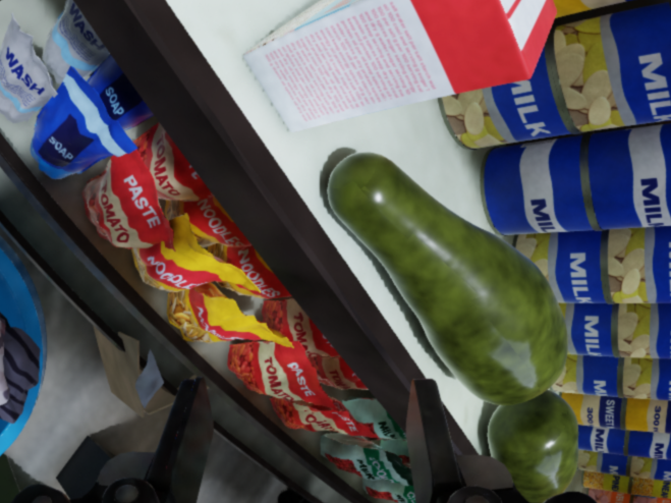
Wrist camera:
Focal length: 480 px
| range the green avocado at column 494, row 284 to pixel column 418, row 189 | 5.7 cm |
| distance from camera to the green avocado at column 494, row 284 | 21.7 cm |
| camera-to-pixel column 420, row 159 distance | 27.6 cm |
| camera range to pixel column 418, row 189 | 20.9 cm |
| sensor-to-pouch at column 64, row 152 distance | 32.8 cm |
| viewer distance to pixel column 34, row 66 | 29.4 cm |
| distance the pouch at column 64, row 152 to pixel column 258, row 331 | 23.1 cm |
